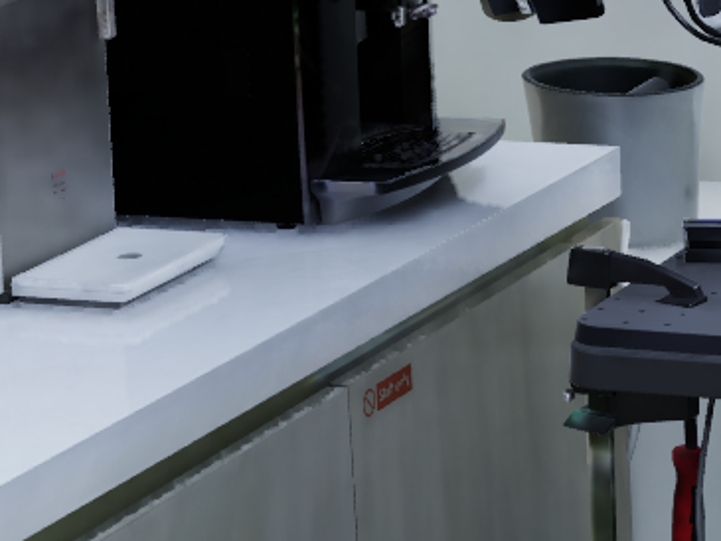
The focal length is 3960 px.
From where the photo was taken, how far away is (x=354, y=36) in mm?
3332

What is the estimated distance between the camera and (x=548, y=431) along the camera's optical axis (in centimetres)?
350.7

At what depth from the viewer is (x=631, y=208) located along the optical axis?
12.304 ft

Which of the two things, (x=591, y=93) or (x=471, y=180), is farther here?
(x=591, y=93)

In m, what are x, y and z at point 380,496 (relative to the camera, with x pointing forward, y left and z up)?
(3.200, -0.016, -0.182)

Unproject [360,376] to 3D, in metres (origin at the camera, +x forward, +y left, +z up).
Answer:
(3.160, 0.000, -0.084)

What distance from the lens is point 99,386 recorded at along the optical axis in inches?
113.23

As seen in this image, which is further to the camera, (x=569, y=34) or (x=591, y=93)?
(x=569, y=34)

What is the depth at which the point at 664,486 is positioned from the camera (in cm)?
367.7

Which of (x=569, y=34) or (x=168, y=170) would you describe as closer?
(x=168, y=170)

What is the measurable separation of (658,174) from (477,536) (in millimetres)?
517

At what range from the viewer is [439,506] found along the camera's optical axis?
330.6cm

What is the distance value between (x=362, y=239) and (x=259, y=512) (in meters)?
0.360

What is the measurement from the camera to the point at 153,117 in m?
3.358

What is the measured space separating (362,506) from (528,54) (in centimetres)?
103.4

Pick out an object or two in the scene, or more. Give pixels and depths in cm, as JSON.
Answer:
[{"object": "coffee machine tray", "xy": [366, 180], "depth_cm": 329.9}, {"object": "drip tray", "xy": [149, 285], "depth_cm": 311.2}, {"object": "flat rectangular plate", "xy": [131, 251], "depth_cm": 318.3}]

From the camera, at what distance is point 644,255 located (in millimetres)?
3747

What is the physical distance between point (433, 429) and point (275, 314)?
28.0 cm
